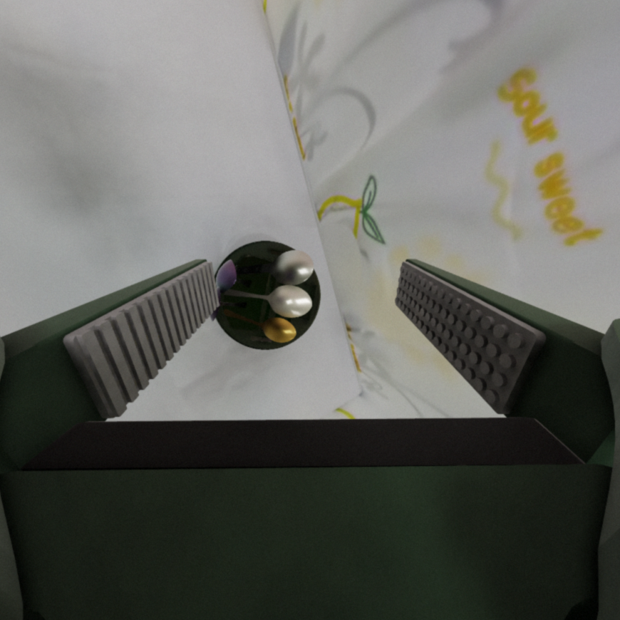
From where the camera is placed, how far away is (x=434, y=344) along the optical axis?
0.08 metres

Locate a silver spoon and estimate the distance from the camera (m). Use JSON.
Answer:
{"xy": [283, 298], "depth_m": 0.260}

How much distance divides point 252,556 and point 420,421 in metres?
0.02

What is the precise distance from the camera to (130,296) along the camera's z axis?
2.35 inches

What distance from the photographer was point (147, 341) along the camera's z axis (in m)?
0.06

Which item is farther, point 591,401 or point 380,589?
point 591,401

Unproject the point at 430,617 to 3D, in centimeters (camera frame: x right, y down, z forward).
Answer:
(0.7, 1.8, 1.3)

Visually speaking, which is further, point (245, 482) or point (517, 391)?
point (517, 391)

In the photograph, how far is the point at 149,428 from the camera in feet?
0.08

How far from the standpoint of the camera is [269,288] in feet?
0.97

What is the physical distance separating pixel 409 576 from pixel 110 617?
0.058 ft

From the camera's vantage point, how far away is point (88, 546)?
15mm

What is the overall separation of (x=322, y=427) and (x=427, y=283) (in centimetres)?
7.4

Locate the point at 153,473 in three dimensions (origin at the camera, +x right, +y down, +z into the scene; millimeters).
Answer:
(-14, 14, 20)

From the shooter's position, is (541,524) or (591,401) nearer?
(541,524)

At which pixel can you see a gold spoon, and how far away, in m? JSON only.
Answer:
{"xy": [274, 331], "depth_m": 0.257}

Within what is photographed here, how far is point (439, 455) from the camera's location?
2.2 centimetres

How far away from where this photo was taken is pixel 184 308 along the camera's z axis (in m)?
0.08
